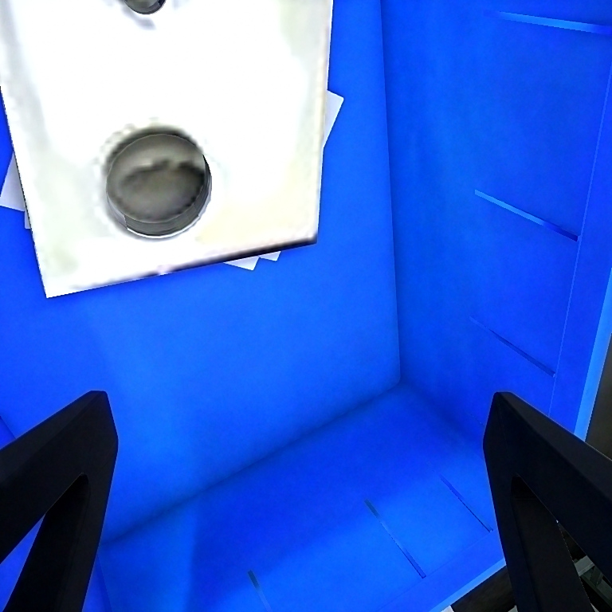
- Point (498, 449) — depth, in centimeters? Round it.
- 10 cm.
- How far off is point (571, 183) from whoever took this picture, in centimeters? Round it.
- 27 cm.
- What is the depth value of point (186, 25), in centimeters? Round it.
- 26 cm.
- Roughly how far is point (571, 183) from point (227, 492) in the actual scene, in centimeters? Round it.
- 34 cm.
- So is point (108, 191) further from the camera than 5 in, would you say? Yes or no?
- Yes.
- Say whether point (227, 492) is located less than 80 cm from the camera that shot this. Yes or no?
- Yes.
